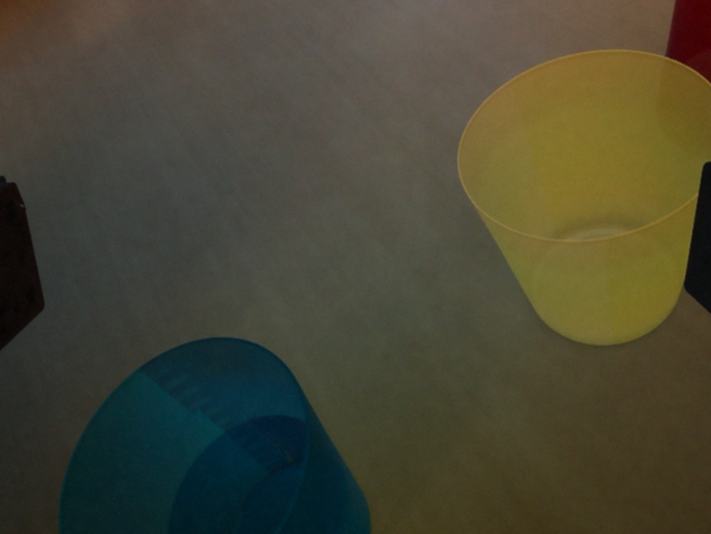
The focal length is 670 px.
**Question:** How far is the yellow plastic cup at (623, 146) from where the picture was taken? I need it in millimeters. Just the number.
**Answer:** 241

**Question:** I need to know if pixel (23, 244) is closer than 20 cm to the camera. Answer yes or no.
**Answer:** yes

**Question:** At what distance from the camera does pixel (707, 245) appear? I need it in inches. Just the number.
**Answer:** 3.6

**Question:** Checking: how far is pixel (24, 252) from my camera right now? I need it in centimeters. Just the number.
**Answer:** 9.5

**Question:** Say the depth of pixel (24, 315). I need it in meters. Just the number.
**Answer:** 0.095

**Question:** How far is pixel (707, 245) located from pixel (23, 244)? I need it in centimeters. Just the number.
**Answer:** 9.5

